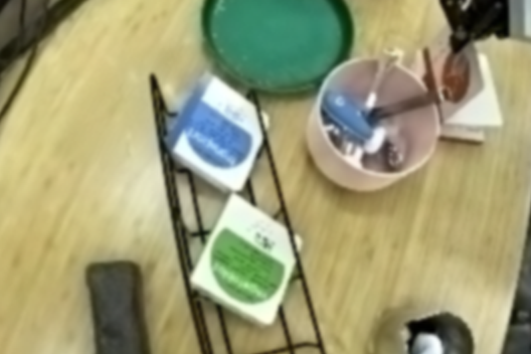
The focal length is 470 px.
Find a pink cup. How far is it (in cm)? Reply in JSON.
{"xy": [349, 80], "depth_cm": 51.0}
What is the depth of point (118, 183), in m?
0.464
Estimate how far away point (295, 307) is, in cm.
45.6
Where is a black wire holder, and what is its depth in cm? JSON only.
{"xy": [301, 275], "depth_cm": 41.7}
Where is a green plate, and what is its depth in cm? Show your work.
Position in the image: (263, 24)
Edges: (201, 26), (353, 26)
Size in pixels = 353 - 201 = 152 px
Physical size ≈ 18.7 cm
Distance from the camera = focal length * physical size / size in pixels = 470 * 18.7 / 152 = 57.8 cm
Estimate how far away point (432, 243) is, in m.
0.510
